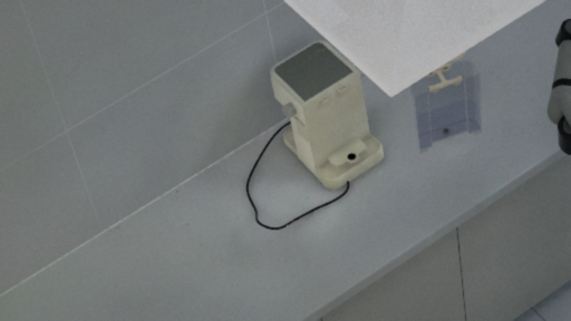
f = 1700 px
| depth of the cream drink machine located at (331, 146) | 4.5 m |
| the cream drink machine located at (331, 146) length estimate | 0.4 m |
